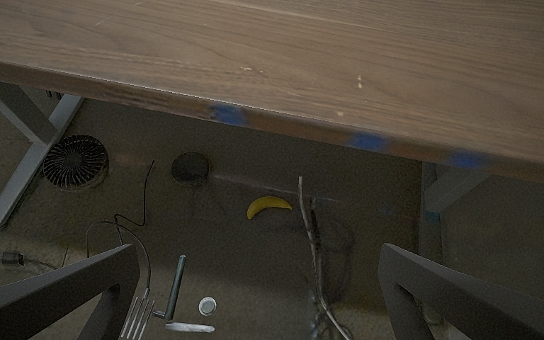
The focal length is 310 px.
[request] Measure how far the spot at pixel [474, 108] sits above or below the gripper's centerline in the wrist view. (Unit: inches) Leave out the unit. Use signs: + is up.
[reply] 1.3
[request] Measure how far the spot at pixel [534, 65] sits above or below the gripper's centerline in the wrist view. (Unit: inches) Leave out the unit. Use signs: + is up.
[reply] 2.4
[request] Measure how far the spot at pixel [391, 89] sits above or below the gripper's centerline in the wrist view. (Unit: inches) Leave out the unit. Count up as positive.
[reply] 1.8
[request] how far do I still have to push forward to be even with the spot at pixel [474, 108]
(Unit: inches) Leave out the unit.
[reply] 5.2
[request] What forward advance puts the fingertips level with the spot at pixel [534, 65], in inches? Leave out the unit.
[reply] 6.8
[request] My fingers vs the spot at pixel [534, 65]: how far apart, left to right, in inches? Leave out the unit. Use signs: + is left.
[reply] -8.6
[request] How far must I translate sideways so my jaws align with the spot at pixel [474, 108], in inches? Leave out the unit. Use signs: + is left.
[reply] -6.0
[request] How far is the spot at pixel [391, 89] from me, looking through this camera, in inches? Leave out the unit.
[reply] 9.1
